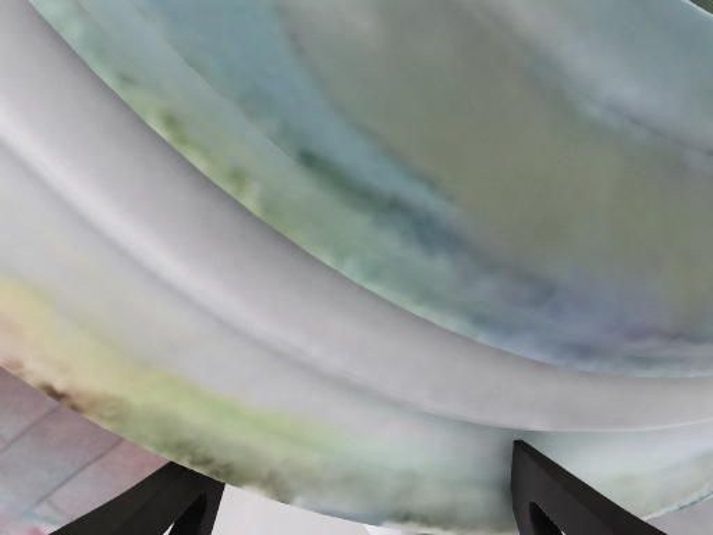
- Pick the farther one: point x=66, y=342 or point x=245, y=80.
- point x=66, y=342
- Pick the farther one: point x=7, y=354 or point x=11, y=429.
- point x=11, y=429
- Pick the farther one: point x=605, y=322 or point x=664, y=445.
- point x=664, y=445
